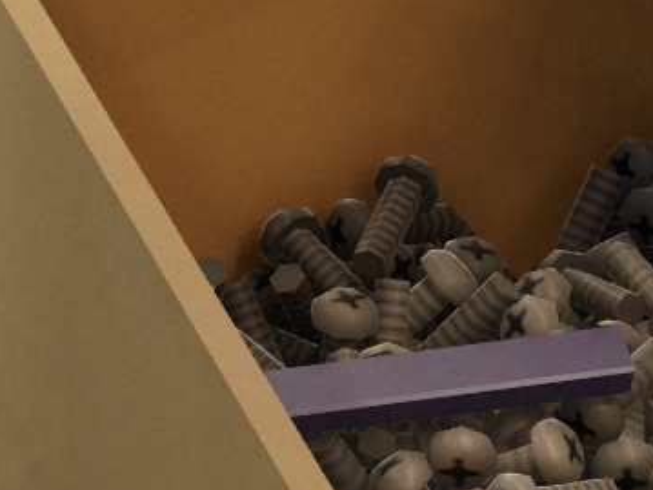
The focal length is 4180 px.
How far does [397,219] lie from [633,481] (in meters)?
0.047

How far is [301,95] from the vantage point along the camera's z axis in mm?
508

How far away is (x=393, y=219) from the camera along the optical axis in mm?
509

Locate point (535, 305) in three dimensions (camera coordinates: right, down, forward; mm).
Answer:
(25, 7, 502)

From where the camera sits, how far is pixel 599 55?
1.713 feet

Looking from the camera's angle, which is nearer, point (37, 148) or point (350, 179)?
point (37, 148)

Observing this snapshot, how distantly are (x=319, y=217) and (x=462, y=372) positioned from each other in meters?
0.050

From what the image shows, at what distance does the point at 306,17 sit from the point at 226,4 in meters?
0.011

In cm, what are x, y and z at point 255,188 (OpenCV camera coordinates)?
(-0.9, -0.7, 51.7)

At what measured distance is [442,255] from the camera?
508 mm

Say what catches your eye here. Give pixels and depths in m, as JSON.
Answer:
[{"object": "rectangular bar", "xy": [401, 399], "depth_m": 0.478}]

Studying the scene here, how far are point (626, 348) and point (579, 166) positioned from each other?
0.056m

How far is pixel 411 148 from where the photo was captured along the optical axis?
52.2 centimetres

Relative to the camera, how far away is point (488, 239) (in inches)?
21.24

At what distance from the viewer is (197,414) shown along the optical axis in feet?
1.269

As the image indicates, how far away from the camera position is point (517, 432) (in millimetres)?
488

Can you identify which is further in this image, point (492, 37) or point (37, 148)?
point (492, 37)

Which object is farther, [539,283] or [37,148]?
[539,283]
